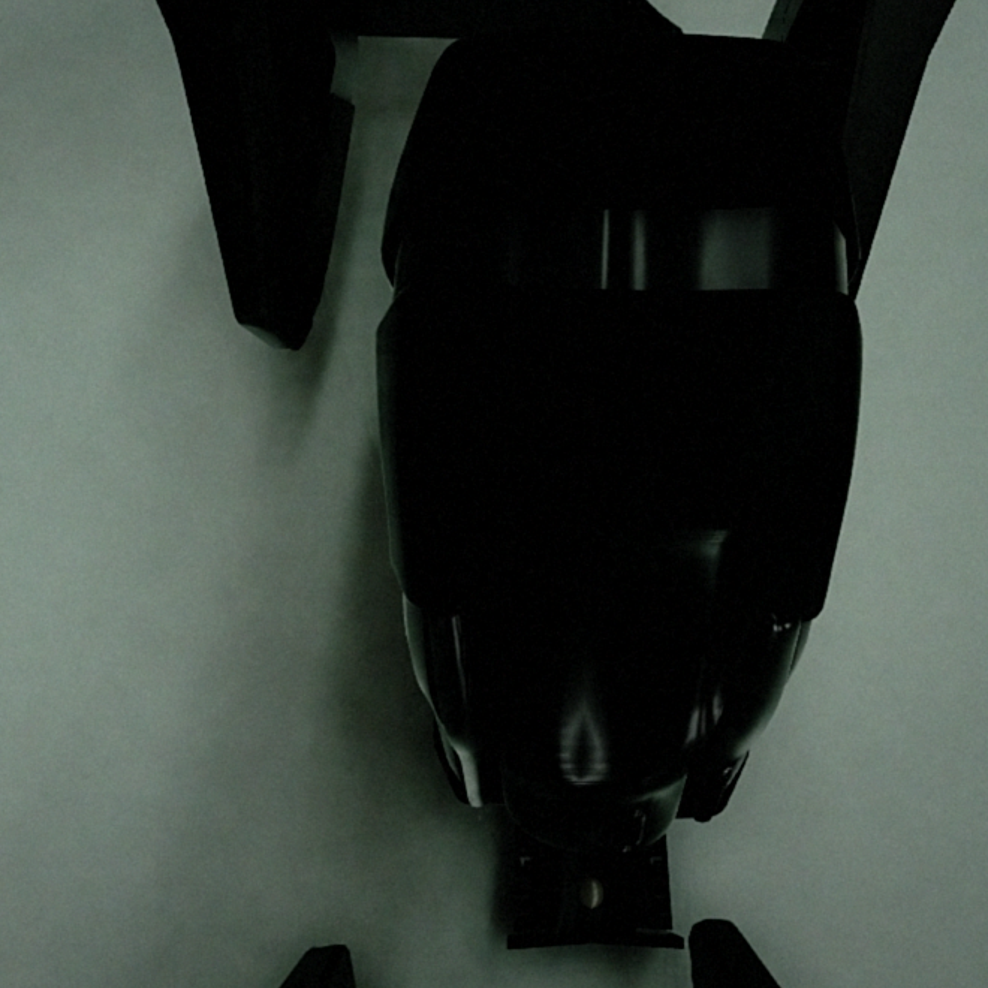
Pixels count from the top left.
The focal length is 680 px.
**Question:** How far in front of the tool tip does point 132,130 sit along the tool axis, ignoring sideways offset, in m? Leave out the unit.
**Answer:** 0.14

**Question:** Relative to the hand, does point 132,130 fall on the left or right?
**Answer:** left

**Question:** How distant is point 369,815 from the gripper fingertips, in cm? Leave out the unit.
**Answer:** 4

